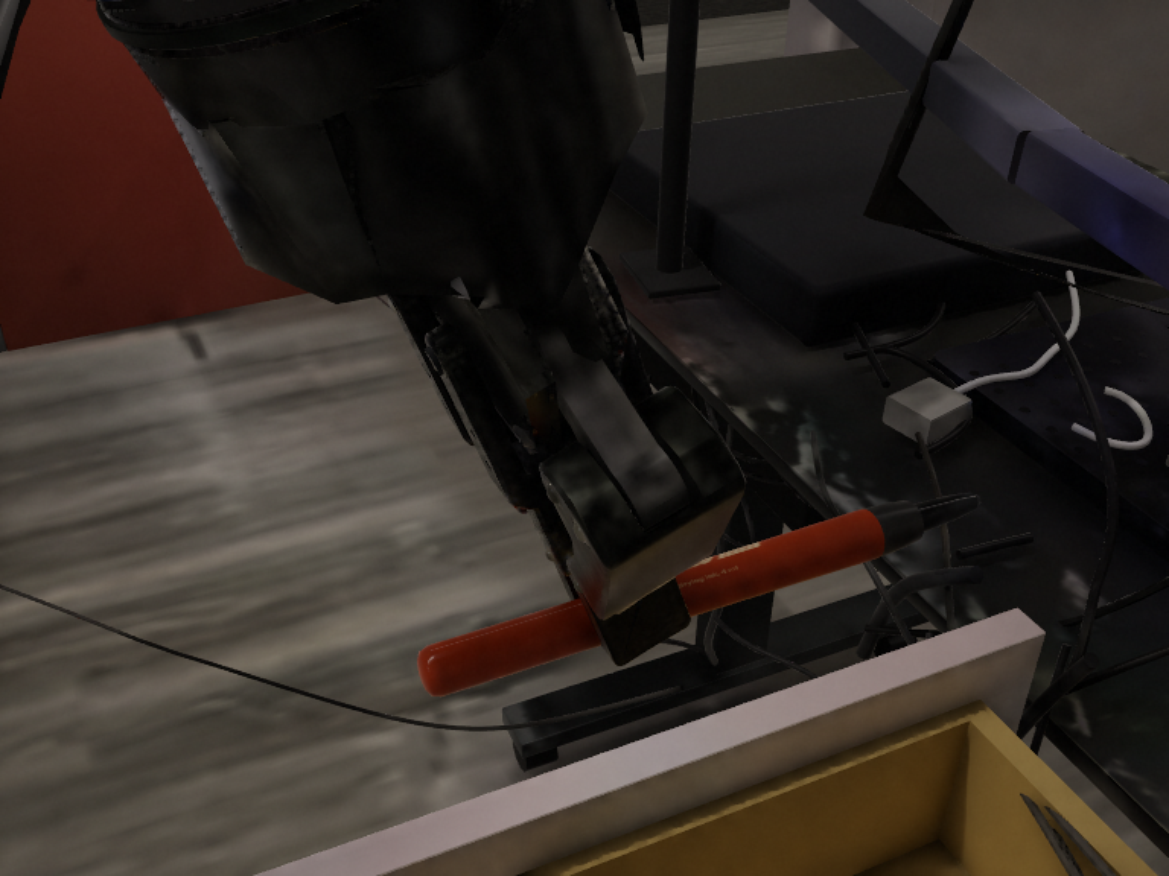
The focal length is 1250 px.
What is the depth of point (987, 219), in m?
0.99
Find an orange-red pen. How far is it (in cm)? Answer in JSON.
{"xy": [859, 531], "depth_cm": 31.9}
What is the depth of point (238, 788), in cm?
152.9
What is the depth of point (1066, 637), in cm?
65.5
